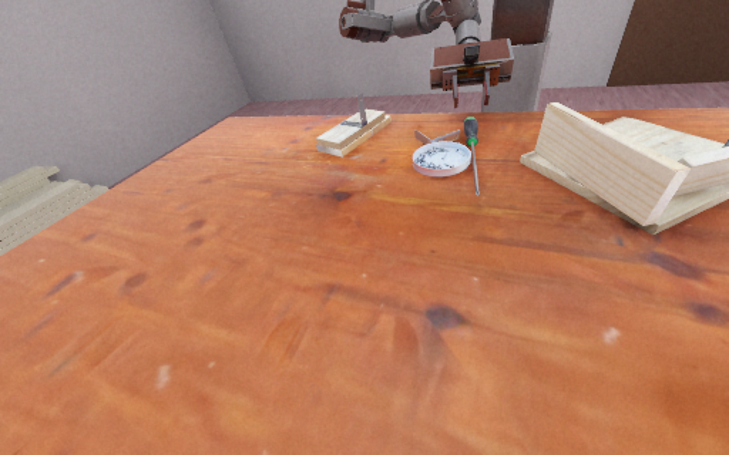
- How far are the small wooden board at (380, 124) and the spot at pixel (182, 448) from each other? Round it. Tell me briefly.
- I'd say 60 cm.
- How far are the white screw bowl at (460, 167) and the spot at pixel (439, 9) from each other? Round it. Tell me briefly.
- I'd say 51 cm.
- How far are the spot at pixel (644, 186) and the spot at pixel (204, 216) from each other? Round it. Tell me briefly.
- I'd say 60 cm.
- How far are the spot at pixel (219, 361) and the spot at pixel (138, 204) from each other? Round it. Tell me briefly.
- I'd say 46 cm.
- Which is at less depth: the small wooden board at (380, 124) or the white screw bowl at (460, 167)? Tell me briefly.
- The white screw bowl is nearer the lens.
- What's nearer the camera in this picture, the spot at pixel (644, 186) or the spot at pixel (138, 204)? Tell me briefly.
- The spot at pixel (644, 186) sits closer.
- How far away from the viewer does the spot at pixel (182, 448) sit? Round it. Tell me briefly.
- Roughly 25 cm from the viewpoint.
